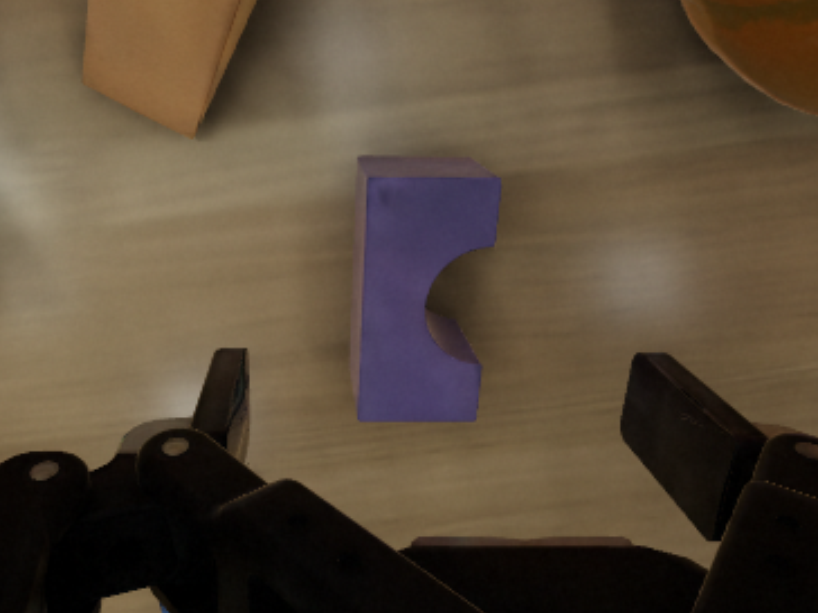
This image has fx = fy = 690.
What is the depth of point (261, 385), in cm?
25.0
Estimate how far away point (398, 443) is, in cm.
26.0
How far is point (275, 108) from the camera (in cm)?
21.6
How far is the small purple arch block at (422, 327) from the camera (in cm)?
20.8
